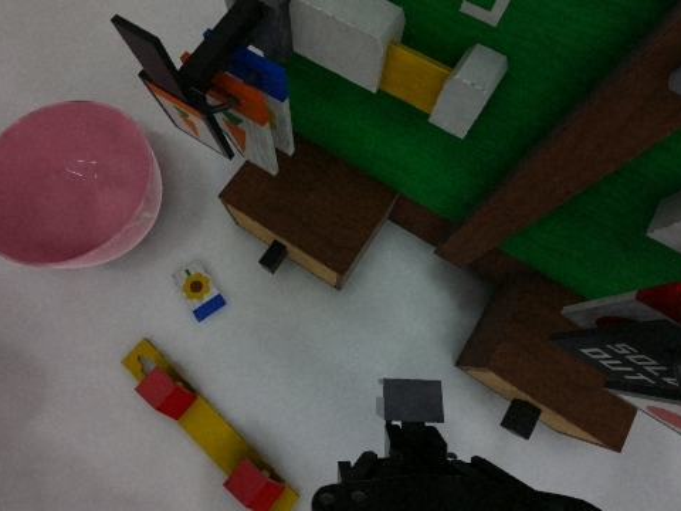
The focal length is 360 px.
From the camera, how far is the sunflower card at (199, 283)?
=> 325 mm
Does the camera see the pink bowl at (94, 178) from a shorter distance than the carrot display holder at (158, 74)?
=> Nope
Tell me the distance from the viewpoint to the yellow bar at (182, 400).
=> 287 mm
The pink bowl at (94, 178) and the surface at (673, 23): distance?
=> 414 mm
